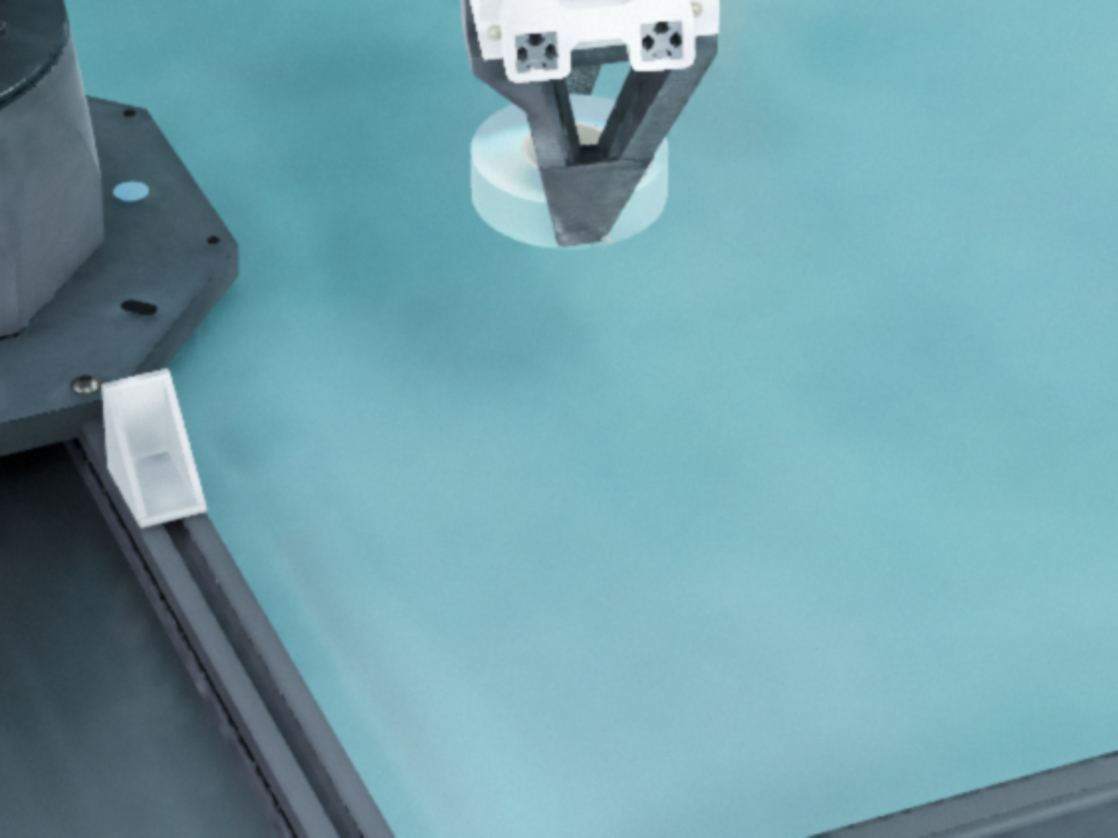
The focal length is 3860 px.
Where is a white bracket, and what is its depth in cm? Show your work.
Pixel: (169, 482)
Edge pixels: (127, 378), (166, 520)
Apparent span = √((166 - 127)² + (520 - 378)²) = 147 px
Real span ≈ 4.0 cm
Distance from the camera = focal length × real span / apparent span = 3860 × 4.0 / 147 = 105.0 cm
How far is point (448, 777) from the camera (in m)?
0.972
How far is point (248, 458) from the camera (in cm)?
108.5
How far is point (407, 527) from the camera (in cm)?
105.9
